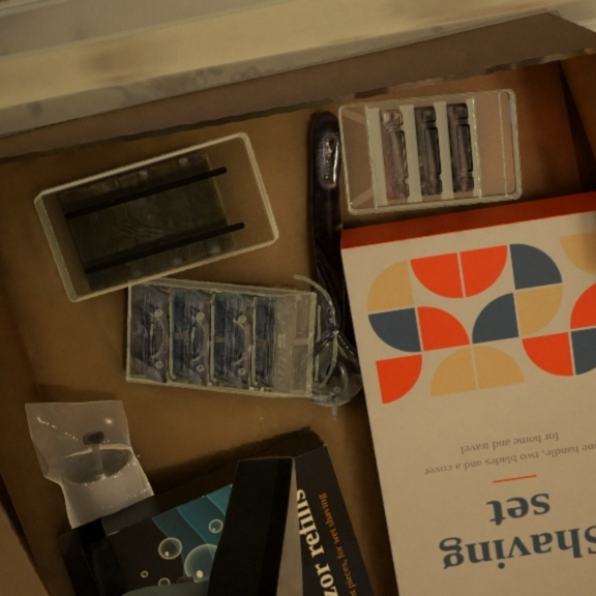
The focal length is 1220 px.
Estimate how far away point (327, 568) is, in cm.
52.4
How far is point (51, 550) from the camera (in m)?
0.49
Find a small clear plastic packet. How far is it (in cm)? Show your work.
Position in the image: (65, 440)
Edges: (70, 402), (109, 515)
Size in pixels = √((109 - 70)² + (515 - 402)²) = 120 px
Physical size ≈ 4.9 cm
Distance from the camera = focal length × physical size / size in pixels = 1220 × 4.9 / 120 = 49.8 cm
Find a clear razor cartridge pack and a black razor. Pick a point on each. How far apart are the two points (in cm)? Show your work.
Clear razor cartridge pack: at (170, 315), depth ≈ 50.2 cm
Black razor: at (326, 157), depth ≈ 49.7 cm
Difference in the image plane ≈ 9.1 cm
Depth difference = 50.2 - 49.7 = 0.5 cm
Distance = √(difference in the image plane² + depth difference²) = √(9.1² + 0.5²) = 9.1 cm
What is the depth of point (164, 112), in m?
0.45
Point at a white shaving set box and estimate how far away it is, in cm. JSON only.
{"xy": [530, 325], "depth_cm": 48.5}
